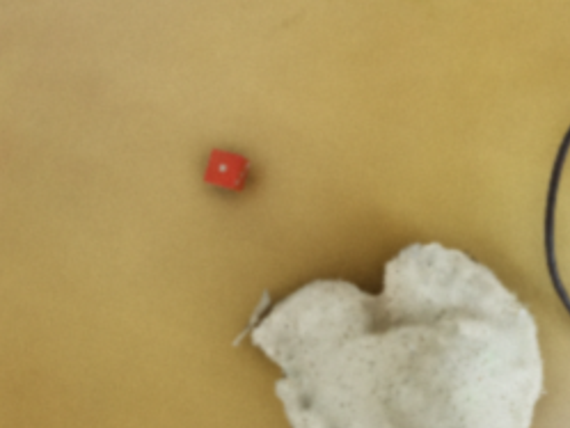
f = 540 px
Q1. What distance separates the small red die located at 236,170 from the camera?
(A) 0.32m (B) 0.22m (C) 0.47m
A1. B

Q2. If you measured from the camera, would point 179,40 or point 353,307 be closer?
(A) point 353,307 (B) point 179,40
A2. A

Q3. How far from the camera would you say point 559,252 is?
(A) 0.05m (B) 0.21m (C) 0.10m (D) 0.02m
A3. B

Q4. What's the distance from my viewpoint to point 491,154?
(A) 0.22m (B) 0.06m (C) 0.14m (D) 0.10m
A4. A

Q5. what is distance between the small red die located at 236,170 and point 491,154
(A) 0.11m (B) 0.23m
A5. A

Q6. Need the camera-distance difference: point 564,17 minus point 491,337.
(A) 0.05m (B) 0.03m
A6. A

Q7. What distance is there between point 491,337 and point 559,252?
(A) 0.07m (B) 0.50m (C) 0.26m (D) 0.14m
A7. A

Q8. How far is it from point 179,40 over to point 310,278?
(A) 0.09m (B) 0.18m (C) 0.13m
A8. C

